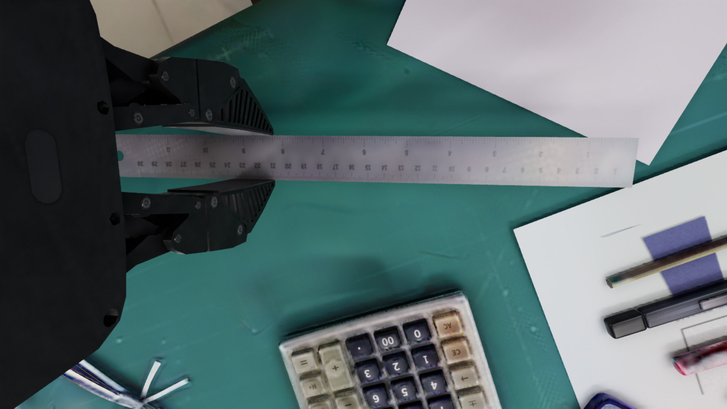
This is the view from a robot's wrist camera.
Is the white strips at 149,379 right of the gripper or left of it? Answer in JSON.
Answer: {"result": "left"}
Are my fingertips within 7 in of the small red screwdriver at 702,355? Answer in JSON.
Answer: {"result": false}
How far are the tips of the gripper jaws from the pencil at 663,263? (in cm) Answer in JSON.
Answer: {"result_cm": 29}
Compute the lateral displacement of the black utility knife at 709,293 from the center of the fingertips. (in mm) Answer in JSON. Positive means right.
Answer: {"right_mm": 311}
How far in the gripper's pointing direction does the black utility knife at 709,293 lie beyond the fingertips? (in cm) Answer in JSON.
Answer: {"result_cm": 4}
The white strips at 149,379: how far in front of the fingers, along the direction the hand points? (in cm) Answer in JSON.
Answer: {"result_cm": 5}
